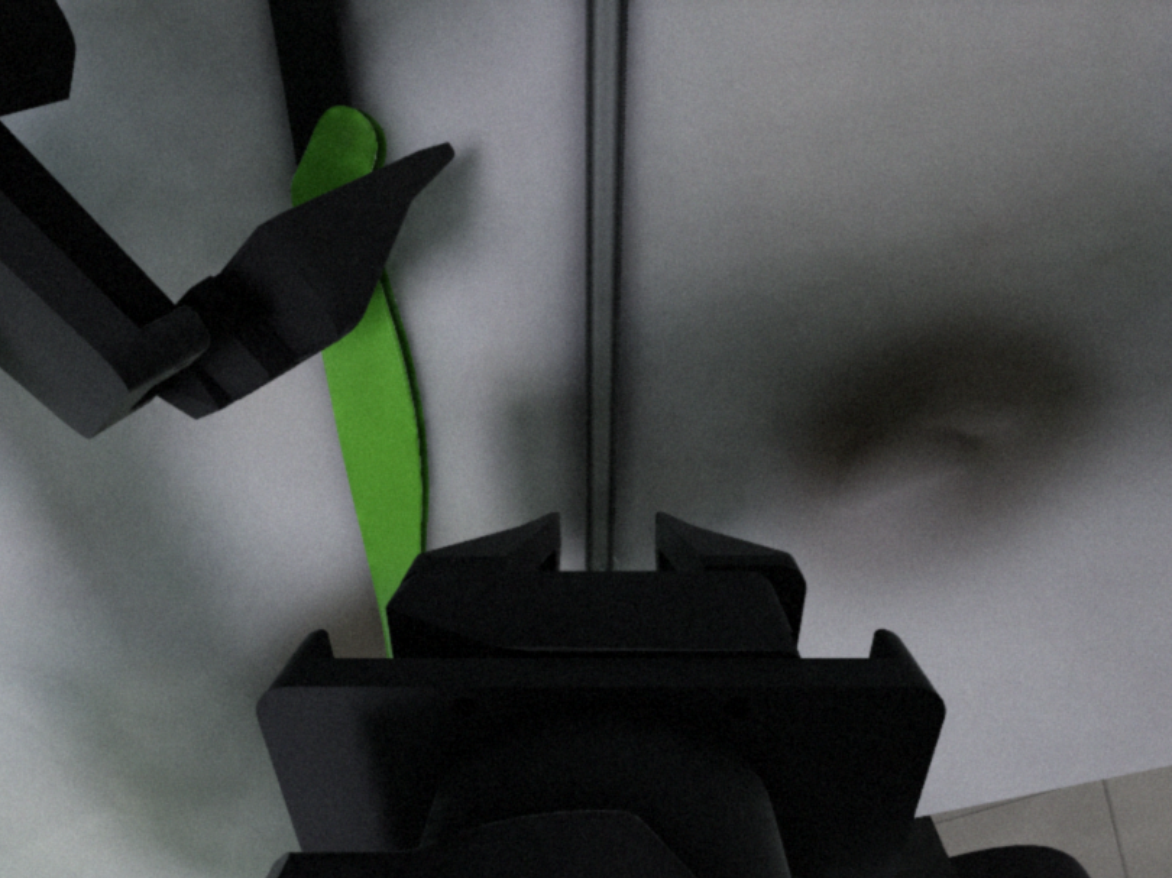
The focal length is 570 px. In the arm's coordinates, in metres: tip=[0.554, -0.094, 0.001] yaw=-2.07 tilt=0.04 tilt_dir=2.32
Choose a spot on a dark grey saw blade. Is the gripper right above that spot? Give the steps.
Dark grey saw blade: at (601, 23)
Spot straight below the gripper: (609, 495)
Offset right in the picture: about -0.001 m
Offset up in the picture: about 0.143 m
Picture right, in the arm's axes = (cos(yaw), sin(yaw)) = (cos(-2.07), sin(-2.07)) = (-0.479, -0.878)
Picture up, in the arm's axes = (-sin(yaw), cos(yaw)) = (0.878, -0.479)
Move = offset right * picture right + offset up * picture up = -0.001 * (-0.479, -0.878) + 0.143 * (0.878, -0.479) = (0.126, -0.068) m
Target = tip + move = (0.554, -0.094) + (0.126, -0.068) = (0.680, -0.162) m
Distance to move = sqrt(0.126^2 + (-0.068)^2) = 0.143 m
Lined up (within 0.02 m)? 0.143 >= 0.02, so no
